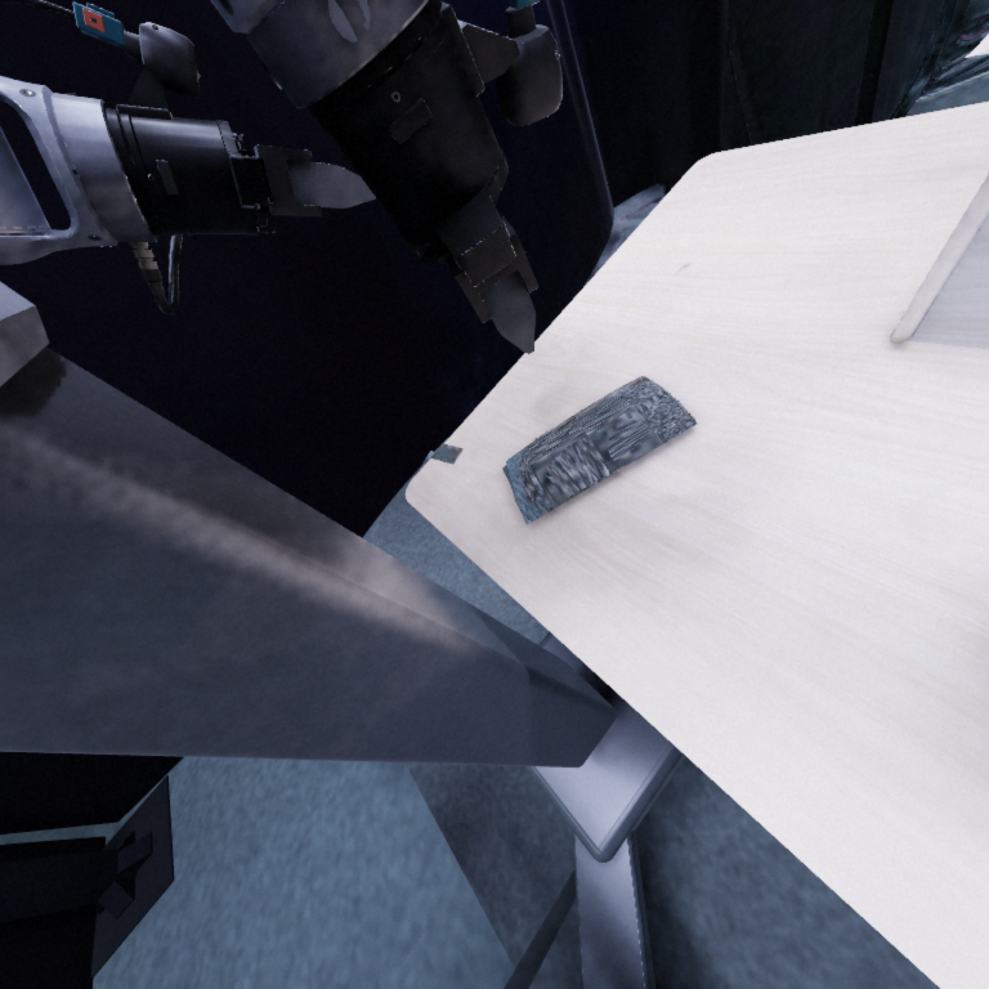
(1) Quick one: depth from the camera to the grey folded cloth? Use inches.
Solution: ~13.4 inches
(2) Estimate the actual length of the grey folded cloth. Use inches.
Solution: ~6.1 inches
